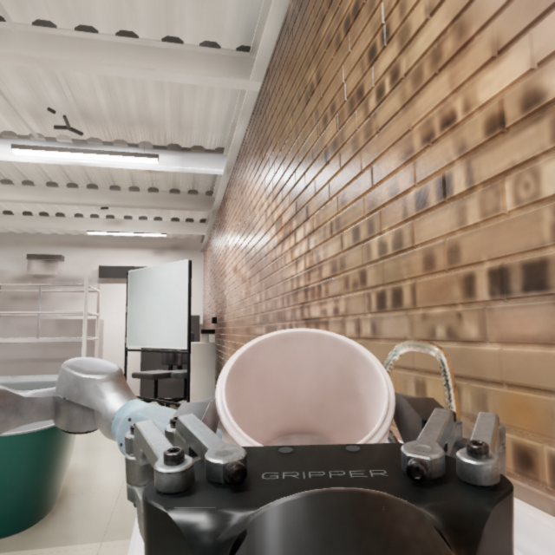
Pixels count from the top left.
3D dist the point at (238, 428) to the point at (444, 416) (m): 0.087
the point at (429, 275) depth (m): 0.851
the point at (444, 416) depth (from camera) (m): 0.142
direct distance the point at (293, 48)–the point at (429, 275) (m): 1.426
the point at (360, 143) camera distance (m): 1.171
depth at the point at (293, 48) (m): 1.888
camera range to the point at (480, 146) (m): 0.711
